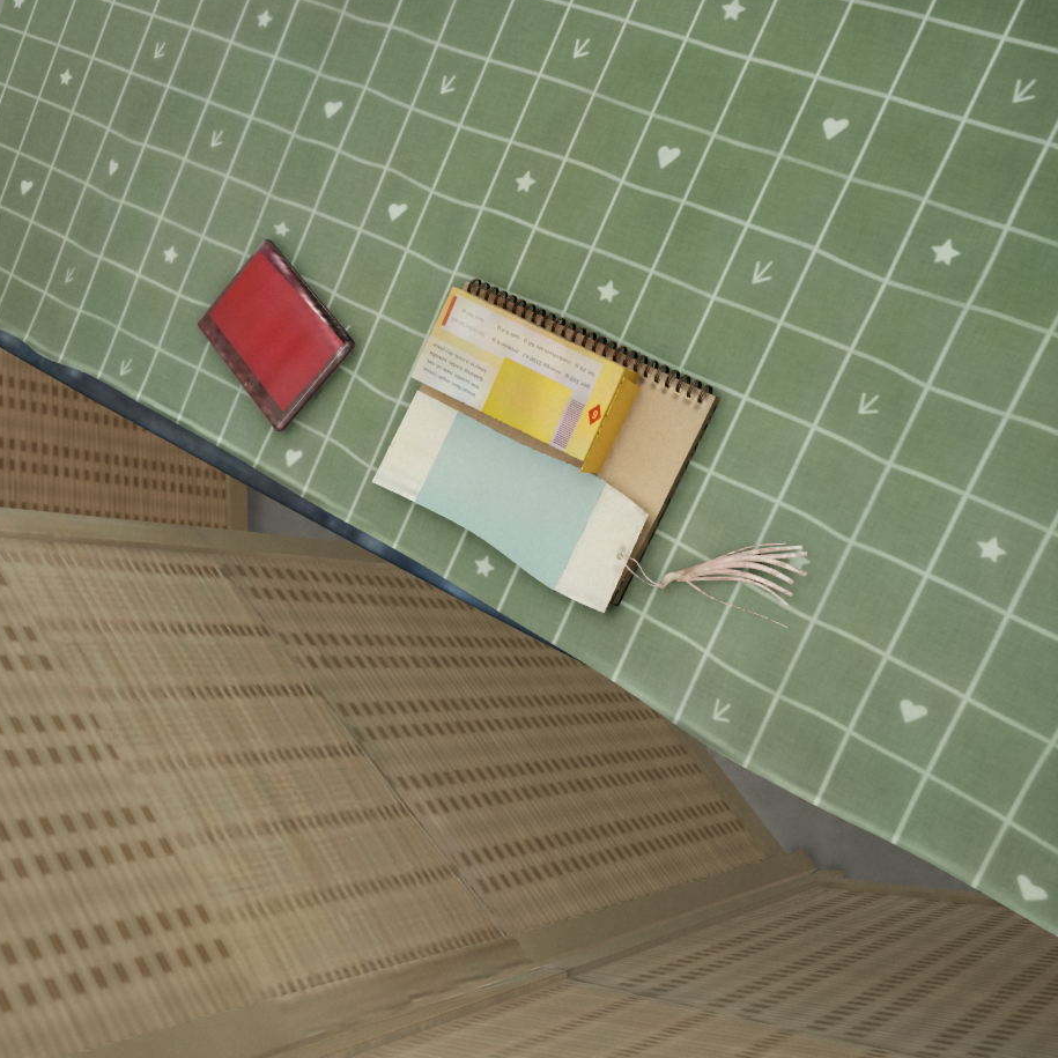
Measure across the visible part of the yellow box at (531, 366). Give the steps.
Real size: about 6.7 cm
Opposite edges: (505, 423), (549, 330)
Size in pixels = sqrt((549 - 505)^2 + (423 - 330)^2) = 103 px
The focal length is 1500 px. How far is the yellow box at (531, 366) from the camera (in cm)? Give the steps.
Depth = focal length * real size / size in pixels = 1500 * 6.7 / 103 = 97.6 cm
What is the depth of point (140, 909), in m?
0.864
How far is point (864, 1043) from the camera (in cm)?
90.9
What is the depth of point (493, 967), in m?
1.051
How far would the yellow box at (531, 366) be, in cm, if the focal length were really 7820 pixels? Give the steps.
Depth = focal length * real size / size in pixels = 7820 * 6.7 / 103 = 508.7 cm
